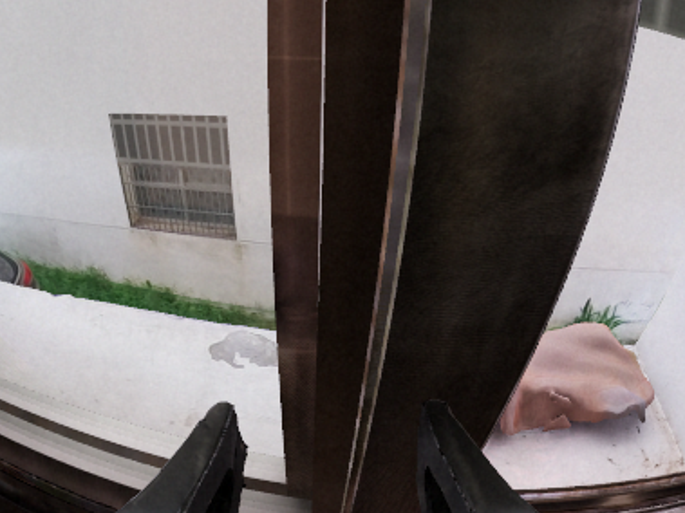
(1) Which sits closer to the camera, point (452,457) or point (577,369), in this frame? Use a full sentence.
Solution: Looking at point (452,457) and point (577,369), what sits nearer the lens is point (452,457).
(2) I'd like the distance from the camera to point (8,466). Use a full sentence.
Solution: The camera is separated from point (8,466) by 248 mm.
(3) If you measured straight from point (8,466) to point (579,156) with a ruler, what would you get? Use a full sentence.
Solution: The Euclidean distance from point (8,466) to point (579,156) measures 386 mm.
(4) closest to cam between point (380,448) and point (590,11)? Use a full sentence.
Solution: Measured from the camera, the closer of point (380,448) and point (590,11) is point (590,11).
